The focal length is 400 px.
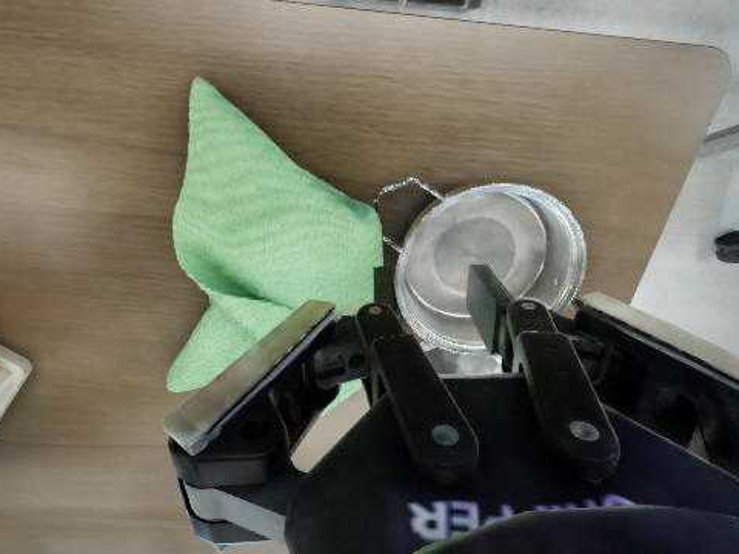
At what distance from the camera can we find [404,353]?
96mm

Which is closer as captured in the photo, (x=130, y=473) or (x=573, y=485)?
(x=573, y=485)

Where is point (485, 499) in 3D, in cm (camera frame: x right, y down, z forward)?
(2.0, 3.8, 6.8)

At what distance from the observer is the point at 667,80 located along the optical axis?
7.81 inches

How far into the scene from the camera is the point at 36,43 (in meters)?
0.182

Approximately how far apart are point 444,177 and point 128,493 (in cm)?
34.5

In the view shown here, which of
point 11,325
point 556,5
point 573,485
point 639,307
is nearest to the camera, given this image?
point 573,485

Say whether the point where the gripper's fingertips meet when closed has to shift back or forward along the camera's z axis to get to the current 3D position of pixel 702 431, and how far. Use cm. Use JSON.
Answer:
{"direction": "back", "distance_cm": 8.4}

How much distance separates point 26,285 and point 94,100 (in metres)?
0.124

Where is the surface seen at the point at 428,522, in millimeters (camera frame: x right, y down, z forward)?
(10, 40, 65)

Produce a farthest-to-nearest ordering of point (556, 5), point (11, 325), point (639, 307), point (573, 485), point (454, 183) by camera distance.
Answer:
point (639, 307) → point (556, 5) → point (11, 325) → point (454, 183) → point (573, 485)

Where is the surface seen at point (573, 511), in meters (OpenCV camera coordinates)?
(0.021, 0.024, 0.041)

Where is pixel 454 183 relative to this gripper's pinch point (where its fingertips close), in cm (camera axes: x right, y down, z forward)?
(2.1, -5.4, 4.5)

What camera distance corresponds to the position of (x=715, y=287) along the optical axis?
105.4cm

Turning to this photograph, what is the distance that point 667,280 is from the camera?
3.421ft

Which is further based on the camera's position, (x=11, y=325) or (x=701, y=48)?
(x=11, y=325)

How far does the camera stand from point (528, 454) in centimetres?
7.7

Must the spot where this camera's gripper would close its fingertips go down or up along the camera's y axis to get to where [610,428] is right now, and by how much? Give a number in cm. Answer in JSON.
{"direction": "down", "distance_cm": 2.4}

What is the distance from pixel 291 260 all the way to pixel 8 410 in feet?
0.860

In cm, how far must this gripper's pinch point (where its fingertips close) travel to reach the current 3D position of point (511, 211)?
8.5

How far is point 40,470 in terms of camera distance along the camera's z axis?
0.304 m

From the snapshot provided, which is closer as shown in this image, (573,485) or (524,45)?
(573,485)

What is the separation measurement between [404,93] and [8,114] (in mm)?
199

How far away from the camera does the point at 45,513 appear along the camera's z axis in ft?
1.069

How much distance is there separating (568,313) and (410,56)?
18.0 centimetres

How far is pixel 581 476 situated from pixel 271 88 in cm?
19.7

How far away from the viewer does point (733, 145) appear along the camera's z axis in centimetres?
77.7
